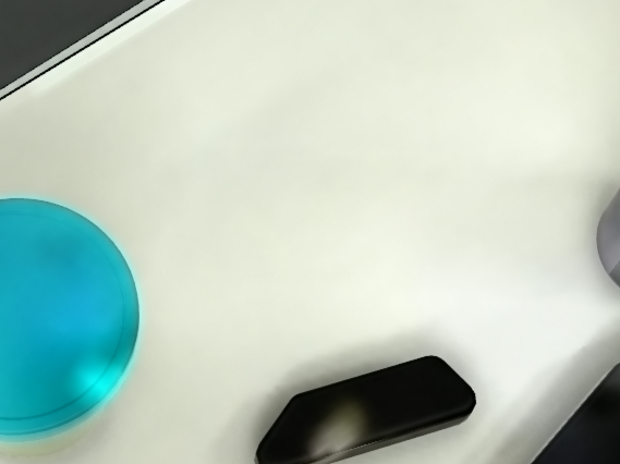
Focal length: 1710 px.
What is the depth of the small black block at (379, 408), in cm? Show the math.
Physical span ≈ 7.0 cm
Endpoints: (258, 445), (467, 382)
Span in pixels = √((467 − 258)² + (445 − 382)²) = 218 px
Distance = focal length × physical span ÷ span in pixels = 1710 × 7.0 ÷ 218 = 54.9 cm
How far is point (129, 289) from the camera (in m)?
0.50
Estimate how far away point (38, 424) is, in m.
0.48
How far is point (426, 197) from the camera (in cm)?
58.7
